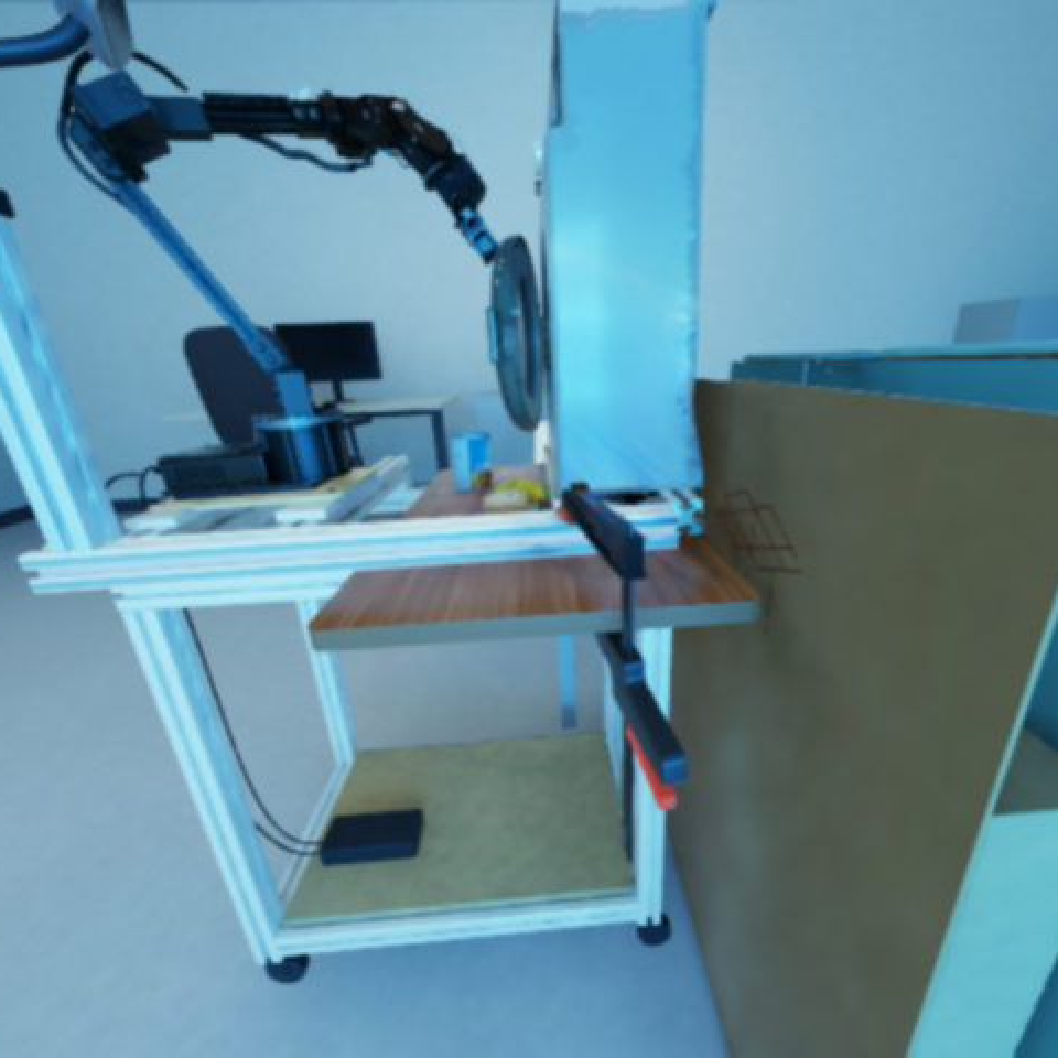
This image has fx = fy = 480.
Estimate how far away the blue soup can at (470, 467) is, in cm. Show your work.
Physical span ≈ 9.3 cm
Edges: (470, 432), (470, 491)
Span in pixels = 491 − 432 = 59 px
Depth = focal length × physical span / span in pixels = 480 × 9.3 / 59 = 75.7 cm
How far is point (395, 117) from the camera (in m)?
0.541
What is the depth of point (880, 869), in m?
0.326
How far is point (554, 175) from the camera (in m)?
0.443
